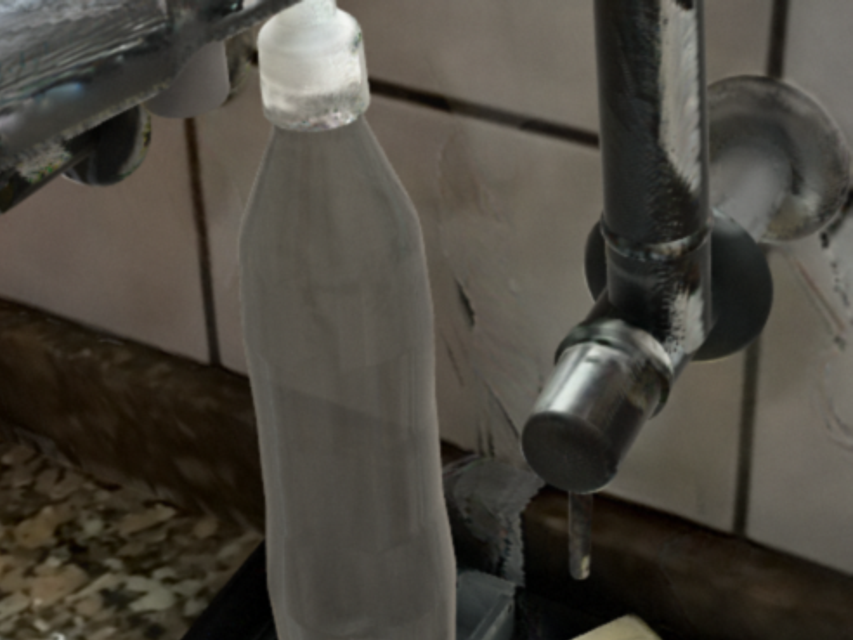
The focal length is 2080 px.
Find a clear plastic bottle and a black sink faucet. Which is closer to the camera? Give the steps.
Clear plastic bottle: pixel (338, 547), depth ≈ 61.1 cm
Black sink faucet: pixel (703, 144), depth ≈ 47.8 cm
Comparison: 47.8 < 61.1
Answer: black sink faucet
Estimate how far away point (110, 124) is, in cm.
61.6
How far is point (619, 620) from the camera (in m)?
0.65
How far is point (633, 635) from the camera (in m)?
0.64
